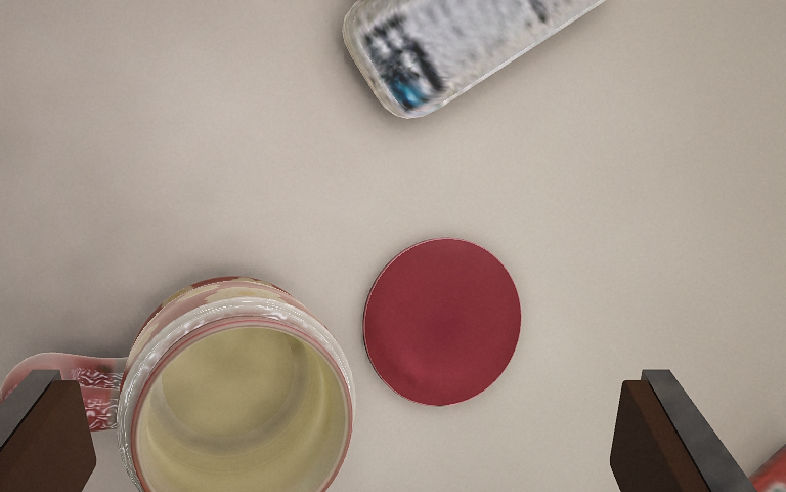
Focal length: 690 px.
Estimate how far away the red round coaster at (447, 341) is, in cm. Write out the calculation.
Physical size ≈ 9.0 cm
Opposite edges: (404, 397), (479, 246)
Apparent size = sqrt((479 - 404)^2 + (397 - 246)^2) = 169 px
Depth = focal length * physical size / apparent size = 690 * 9.0 / 169 = 36.7 cm
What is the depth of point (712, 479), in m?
0.08
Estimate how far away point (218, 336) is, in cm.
32.9
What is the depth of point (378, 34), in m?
0.32
